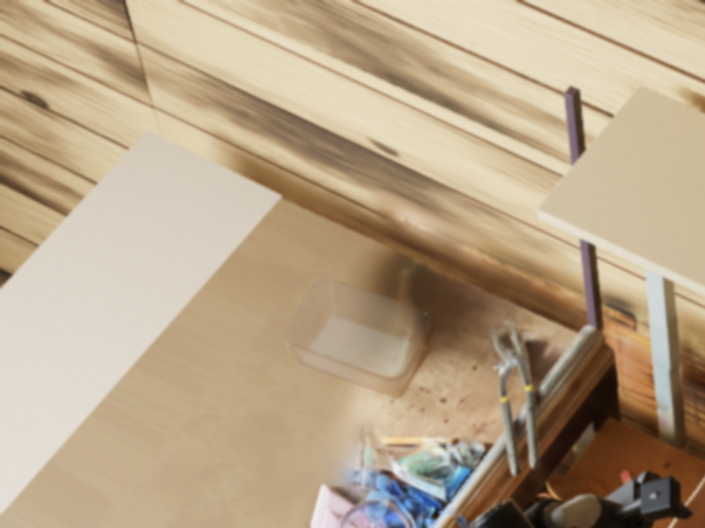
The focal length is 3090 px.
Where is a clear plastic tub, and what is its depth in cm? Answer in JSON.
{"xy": [389, 349], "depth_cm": 391.1}
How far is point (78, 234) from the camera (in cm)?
406.6
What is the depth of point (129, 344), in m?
3.955
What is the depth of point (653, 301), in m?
3.684
